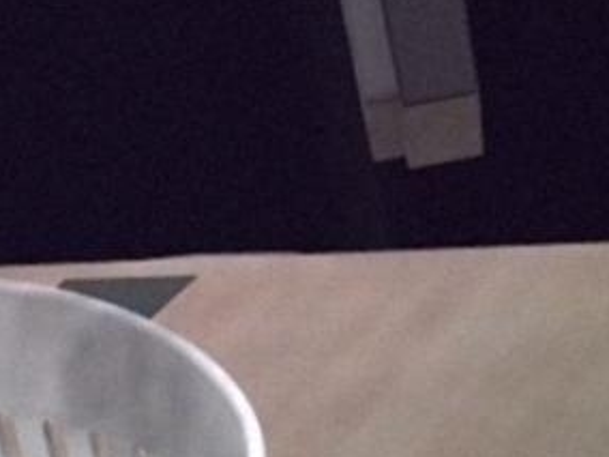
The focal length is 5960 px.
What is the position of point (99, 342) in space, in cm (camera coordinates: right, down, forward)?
(-1.9, 1.0, 54.8)

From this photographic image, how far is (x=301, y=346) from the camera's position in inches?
31.06

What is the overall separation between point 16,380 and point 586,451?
0.187 metres

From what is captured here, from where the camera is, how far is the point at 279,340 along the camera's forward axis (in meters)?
0.792

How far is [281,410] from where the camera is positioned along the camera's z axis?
2.526 feet

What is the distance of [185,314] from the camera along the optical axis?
0.808m

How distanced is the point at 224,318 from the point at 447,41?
0.961ft

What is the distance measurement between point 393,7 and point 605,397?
0.799 feet

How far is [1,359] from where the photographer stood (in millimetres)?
562

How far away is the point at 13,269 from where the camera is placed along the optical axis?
83.7cm

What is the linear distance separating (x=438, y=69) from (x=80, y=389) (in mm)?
60

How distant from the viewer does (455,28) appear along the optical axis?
0.513m

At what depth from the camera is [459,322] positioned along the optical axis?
2.576 ft

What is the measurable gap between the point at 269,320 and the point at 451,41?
0.947 ft

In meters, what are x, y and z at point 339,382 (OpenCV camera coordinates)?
(0.005, 0.020, 0.775)

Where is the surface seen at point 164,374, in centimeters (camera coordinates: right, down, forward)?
(-1.3, 1.3, 53.8)

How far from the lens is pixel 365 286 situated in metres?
0.804
